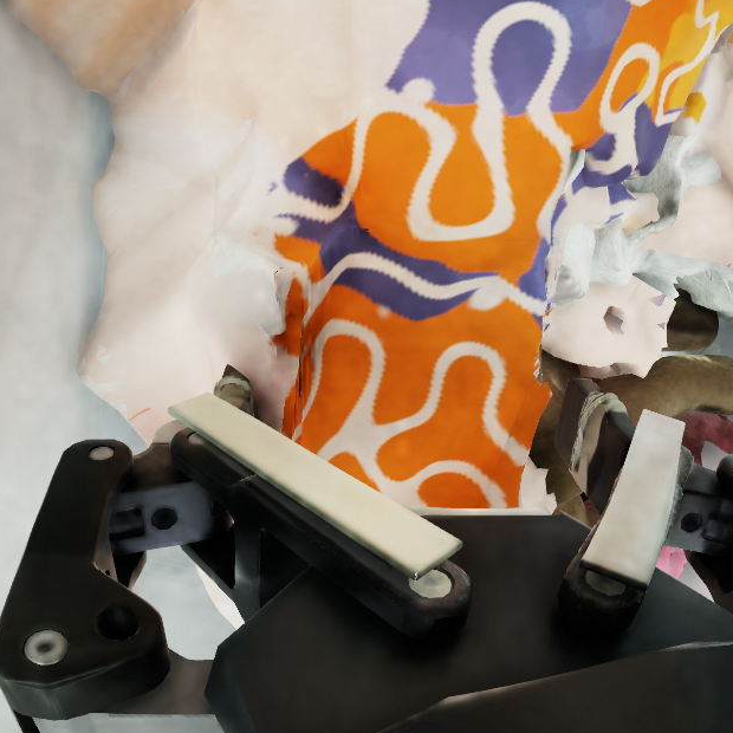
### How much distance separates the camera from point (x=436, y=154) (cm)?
Maybe 11.0 centimetres.

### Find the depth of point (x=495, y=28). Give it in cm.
I'd say 9.6 centimetres.

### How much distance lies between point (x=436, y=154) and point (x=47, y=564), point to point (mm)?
About 97 millimetres.

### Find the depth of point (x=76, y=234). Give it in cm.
Approximately 19.4 centimetres.

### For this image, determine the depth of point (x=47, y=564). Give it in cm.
7.4 centimetres from the camera.

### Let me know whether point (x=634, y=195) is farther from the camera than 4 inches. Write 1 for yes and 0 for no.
1

